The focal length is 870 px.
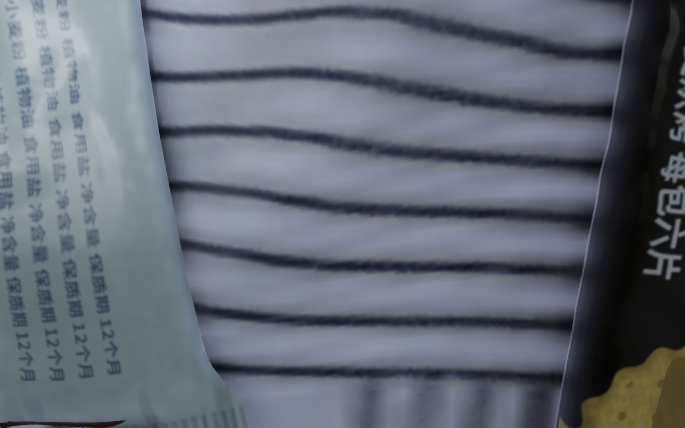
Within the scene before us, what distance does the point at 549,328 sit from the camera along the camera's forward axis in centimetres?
16.3

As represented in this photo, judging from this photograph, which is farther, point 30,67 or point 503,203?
point 503,203

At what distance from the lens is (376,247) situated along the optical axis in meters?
0.150

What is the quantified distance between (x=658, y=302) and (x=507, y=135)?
0.123 feet

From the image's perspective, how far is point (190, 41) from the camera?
0.464 ft

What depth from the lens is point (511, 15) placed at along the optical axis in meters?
0.145

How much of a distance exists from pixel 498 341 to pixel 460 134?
40mm

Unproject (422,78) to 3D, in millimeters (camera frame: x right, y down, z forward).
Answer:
(13, -23, 144)

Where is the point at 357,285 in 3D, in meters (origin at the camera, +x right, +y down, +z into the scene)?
(0.003, 0.012, 0.151)

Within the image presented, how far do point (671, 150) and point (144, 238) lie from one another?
86mm

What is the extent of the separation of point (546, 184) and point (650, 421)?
0.144ft

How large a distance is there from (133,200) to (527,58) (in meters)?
0.070

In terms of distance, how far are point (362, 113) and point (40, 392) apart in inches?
2.74

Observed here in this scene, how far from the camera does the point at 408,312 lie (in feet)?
0.512

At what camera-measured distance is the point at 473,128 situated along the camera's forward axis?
14.9 centimetres

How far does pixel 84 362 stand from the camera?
0.456 feet

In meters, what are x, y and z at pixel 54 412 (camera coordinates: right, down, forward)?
(-0.048, 0.033, 0.143)

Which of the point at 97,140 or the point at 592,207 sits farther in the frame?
the point at 592,207

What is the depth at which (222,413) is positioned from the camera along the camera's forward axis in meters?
0.148

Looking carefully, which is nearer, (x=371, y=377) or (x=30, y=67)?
(x=30, y=67)

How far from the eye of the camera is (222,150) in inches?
5.57
